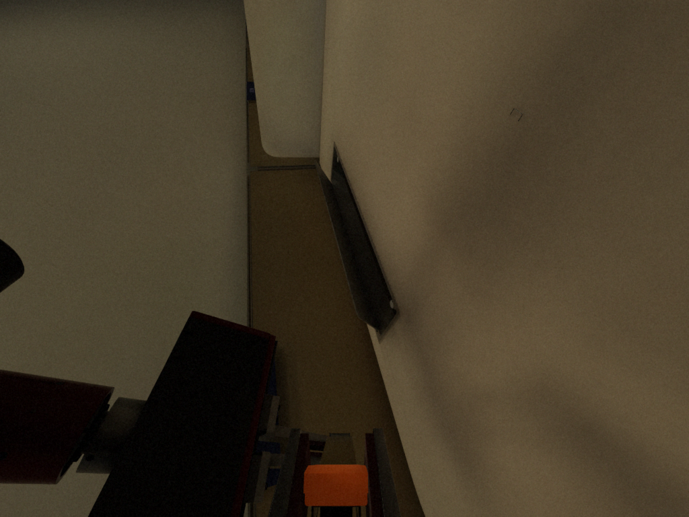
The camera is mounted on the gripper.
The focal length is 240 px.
what is distance of the silver stapler located at 346,480 to the camera
A rough figure will do. Write numbers in words.
=> eight centimetres
Depth estimate for the spot at pixel 171,389, please. A rough figure will do. Write numbers in words.
=> sixteen centimetres
Please tell me the depth of the grey cable hatch lid located at 355,285 as seen from the camera. A rough figure will do. Write numbers in words.
=> forty-seven centimetres
